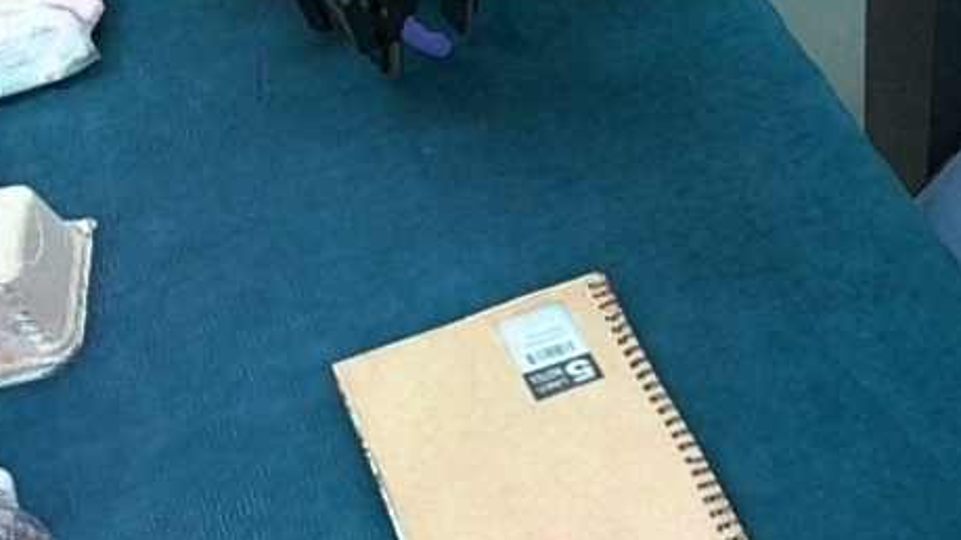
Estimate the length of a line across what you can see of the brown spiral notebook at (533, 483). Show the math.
True size ≈ 14.9 cm
Opposite edges: (399, 537), (684, 424)
Size in pixels = √((684 - 399)² + (537 - 424)²) = 307 px
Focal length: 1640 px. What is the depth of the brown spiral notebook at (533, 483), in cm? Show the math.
Distance = focal length · true size / size in pixels = 1640 · 14.9 / 307 = 79.6 cm
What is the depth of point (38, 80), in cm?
108.3
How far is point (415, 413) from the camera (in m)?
0.826
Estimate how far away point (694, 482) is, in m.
0.775
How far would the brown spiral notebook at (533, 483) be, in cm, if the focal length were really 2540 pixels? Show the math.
Distance = focal length · true size / size in pixels = 2540 · 14.9 / 307 = 123.3 cm
